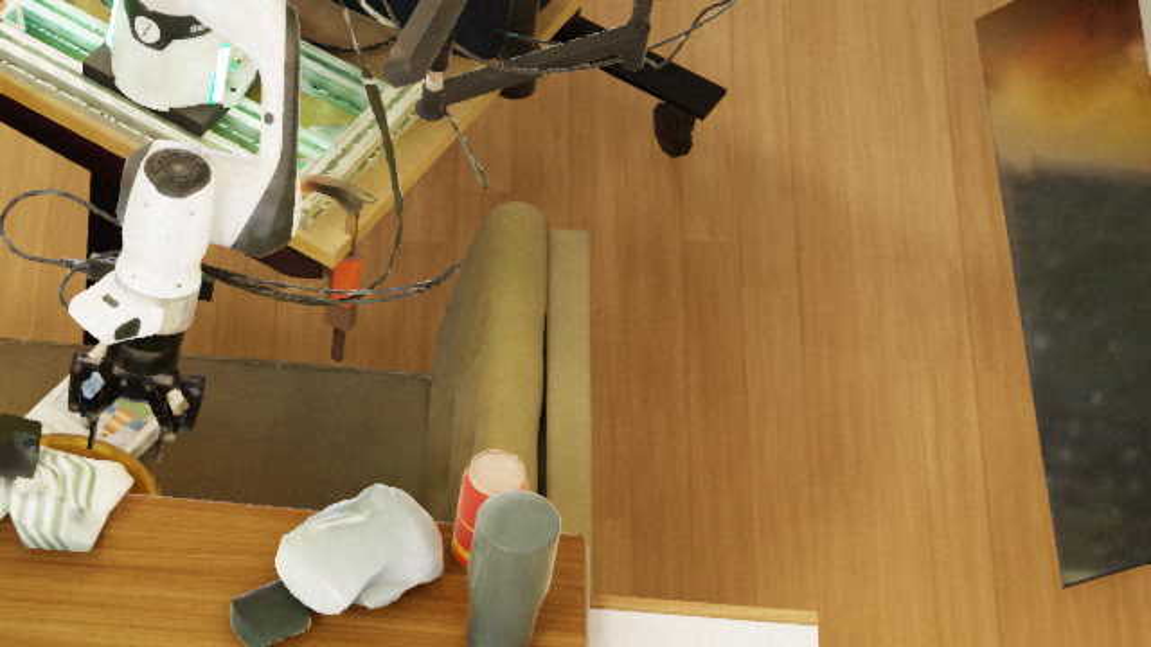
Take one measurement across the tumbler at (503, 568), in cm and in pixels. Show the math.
Real size ≈ 7.6 cm
Edges: (469, 563), (549, 576)
Apparent size = √((549 − 469)² + (576 − 563)²) = 81 px
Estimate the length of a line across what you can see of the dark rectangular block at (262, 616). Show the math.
Real size ≈ 6.7 cm
Edges: (233, 628), (300, 601)
Apparent size = √((300 − 233)² + (628 − 601)²) = 72 px
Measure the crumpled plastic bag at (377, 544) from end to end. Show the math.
Real size ≈ 15.3 cm
Edges: (289, 589), (431, 518)
Apparent size = √((431 − 289)² + (589 − 518)²) = 159 px
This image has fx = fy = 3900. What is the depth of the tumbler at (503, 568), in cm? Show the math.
Distance = focal length × real size ÷ apparent size = 3900 × 7.6 ÷ 81 = 365.9 cm
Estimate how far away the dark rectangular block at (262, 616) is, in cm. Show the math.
Distance = focal length × real size ÷ apparent size = 3900 × 6.7 ÷ 72 = 362.9 cm
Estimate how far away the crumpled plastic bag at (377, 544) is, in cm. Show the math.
Distance = focal length × real size ÷ apparent size = 3900 × 15.3 ÷ 159 = 375.3 cm
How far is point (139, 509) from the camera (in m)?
3.791
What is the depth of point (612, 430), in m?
5.398
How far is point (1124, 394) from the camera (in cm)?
556.0
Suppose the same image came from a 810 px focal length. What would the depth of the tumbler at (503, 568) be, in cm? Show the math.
Distance = focal length × real size ÷ apparent size = 810 × 7.6 ÷ 81 = 76.0 cm
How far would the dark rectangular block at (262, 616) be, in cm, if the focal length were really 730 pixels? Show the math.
Distance = focal length × real size ÷ apparent size = 730 × 6.7 ÷ 72 = 67.9 cm
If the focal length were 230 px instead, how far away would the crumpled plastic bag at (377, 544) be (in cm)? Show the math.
Distance = focal length × real size ÷ apparent size = 230 × 15.3 ÷ 159 = 22.1 cm
